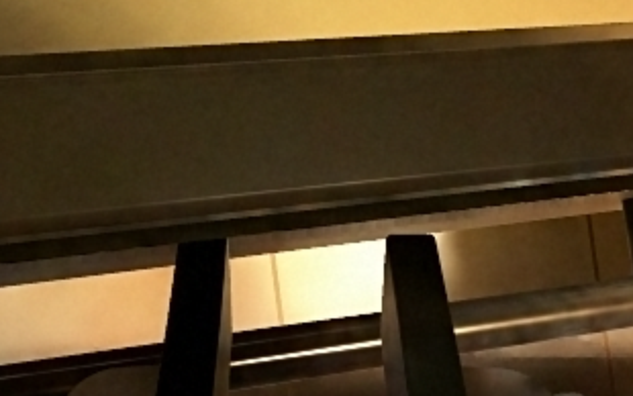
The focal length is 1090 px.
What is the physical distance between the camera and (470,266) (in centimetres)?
113.6

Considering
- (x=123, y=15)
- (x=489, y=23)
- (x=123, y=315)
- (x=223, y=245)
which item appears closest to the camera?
(x=223, y=245)

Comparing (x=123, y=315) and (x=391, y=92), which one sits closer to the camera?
(x=391, y=92)

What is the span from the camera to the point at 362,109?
0.411 ft

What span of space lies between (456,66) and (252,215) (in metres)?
0.030

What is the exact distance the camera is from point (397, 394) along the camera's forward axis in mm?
146

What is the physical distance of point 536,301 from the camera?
9.66 inches

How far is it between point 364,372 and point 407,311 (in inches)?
37.44

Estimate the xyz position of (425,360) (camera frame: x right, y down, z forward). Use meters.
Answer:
(0.014, 0.020, 0.137)

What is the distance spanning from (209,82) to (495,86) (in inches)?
1.40

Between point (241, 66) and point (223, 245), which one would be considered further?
point (223, 245)

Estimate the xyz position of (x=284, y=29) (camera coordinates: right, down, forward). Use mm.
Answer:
(-9, -49, 321)

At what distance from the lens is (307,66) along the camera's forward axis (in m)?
0.123

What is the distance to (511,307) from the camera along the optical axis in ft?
0.796

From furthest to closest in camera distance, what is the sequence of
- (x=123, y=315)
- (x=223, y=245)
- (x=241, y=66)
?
1. (x=123, y=315)
2. (x=223, y=245)
3. (x=241, y=66)

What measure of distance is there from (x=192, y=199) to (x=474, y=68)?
0.126 ft

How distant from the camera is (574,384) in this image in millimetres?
1165

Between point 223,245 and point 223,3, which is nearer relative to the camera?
point 223,245

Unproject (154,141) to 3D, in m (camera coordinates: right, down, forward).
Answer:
(-0.017, -0.006, 0.116)

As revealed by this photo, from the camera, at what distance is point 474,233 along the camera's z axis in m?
1.142

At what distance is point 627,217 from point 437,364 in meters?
0.141

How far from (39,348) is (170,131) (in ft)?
2.951

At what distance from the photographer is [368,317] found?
0.233m
